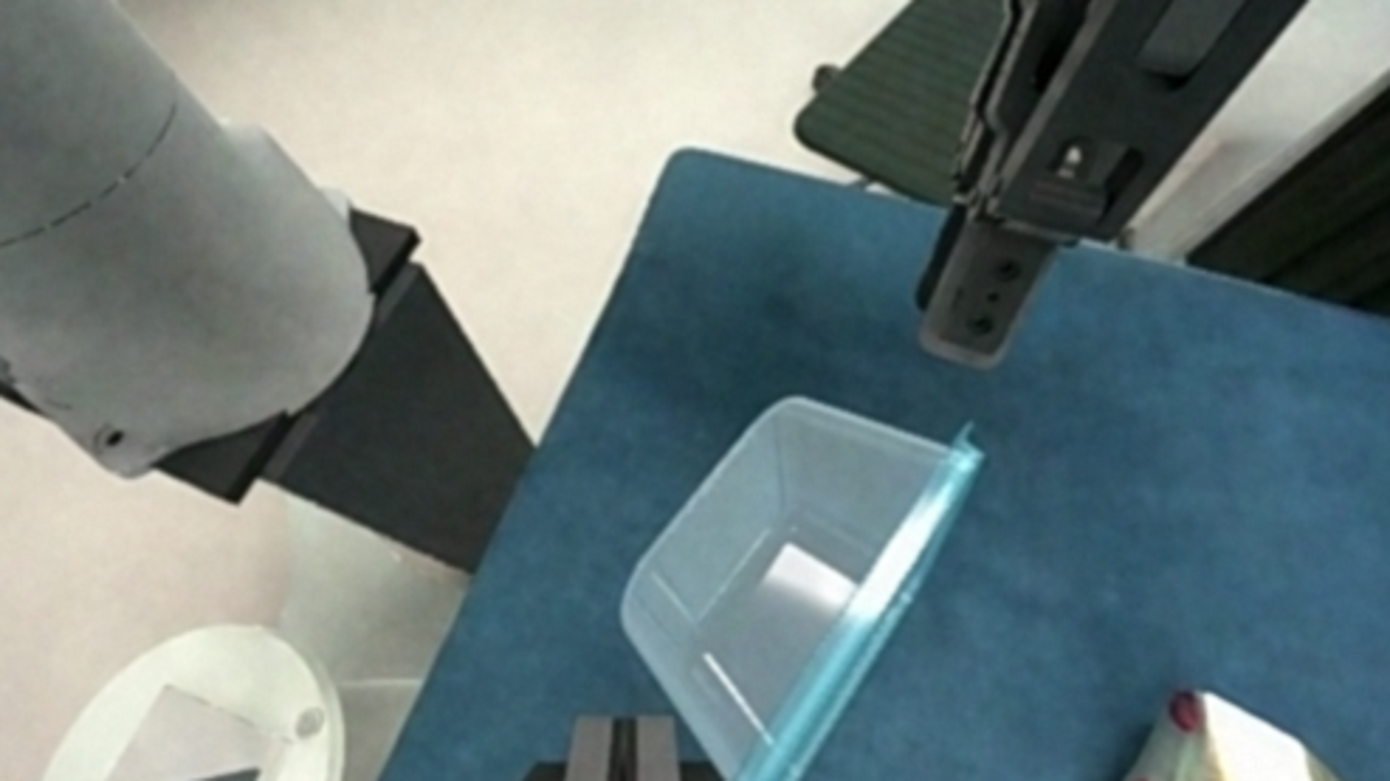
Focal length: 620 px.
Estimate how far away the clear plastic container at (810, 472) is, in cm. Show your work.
Physical size ≈ 9.0 cm
Edges: (668, 695), (852, 415)
Size in the image = sqrt((852 - 668)^2 + (695 - 415)^2) = 335 px
Depth = focal length * physical size / size in the image = 620 * 9.0 / 335 = 16.7 cm
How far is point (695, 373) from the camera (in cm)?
32.4
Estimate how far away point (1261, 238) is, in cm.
87.9
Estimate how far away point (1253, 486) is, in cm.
28.3
